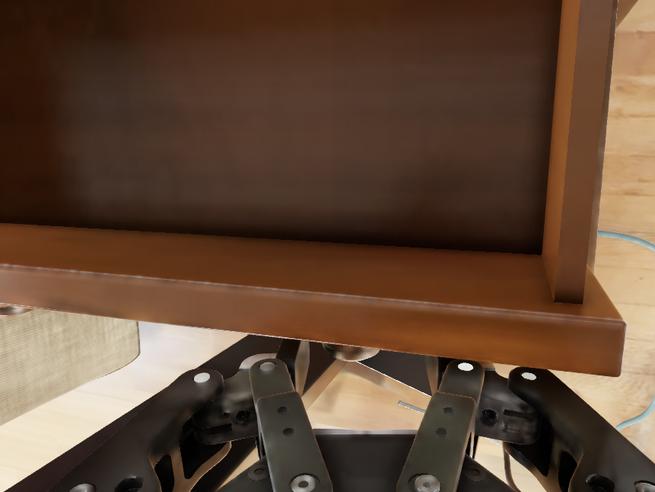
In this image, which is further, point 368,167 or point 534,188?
point 368,167

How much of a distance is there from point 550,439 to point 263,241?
0.158m

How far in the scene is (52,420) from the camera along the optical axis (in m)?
1.138

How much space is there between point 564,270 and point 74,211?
0.888 feet

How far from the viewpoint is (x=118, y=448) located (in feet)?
0.406

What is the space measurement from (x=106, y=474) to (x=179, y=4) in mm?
221

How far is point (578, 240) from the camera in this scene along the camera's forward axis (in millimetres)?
137

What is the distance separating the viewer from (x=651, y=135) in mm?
634

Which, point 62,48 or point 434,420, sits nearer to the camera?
point 434,420

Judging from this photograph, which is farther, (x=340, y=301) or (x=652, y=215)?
(x=652, y=215)

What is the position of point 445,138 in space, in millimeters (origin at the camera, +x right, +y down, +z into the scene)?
(53, -48, 219)

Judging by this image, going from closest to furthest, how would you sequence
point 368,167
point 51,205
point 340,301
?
point 340,301, point 368,167, point 51,205

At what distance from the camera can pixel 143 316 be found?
0.180 metres

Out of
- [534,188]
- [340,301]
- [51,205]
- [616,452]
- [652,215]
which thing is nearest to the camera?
[616,452]

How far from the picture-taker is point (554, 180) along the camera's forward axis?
16.9 centimetres

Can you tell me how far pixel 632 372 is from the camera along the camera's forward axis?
688mm

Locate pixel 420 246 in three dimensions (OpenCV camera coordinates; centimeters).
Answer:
(4.4, 0.0, 23.1)

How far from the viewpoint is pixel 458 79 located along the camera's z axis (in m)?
0.213

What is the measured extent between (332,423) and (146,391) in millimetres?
399

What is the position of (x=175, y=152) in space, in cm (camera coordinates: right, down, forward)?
(-7.9, -4.9, 27.1)

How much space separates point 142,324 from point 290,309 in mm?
922

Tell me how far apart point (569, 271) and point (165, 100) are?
0.216 meters

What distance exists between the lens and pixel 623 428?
705mm
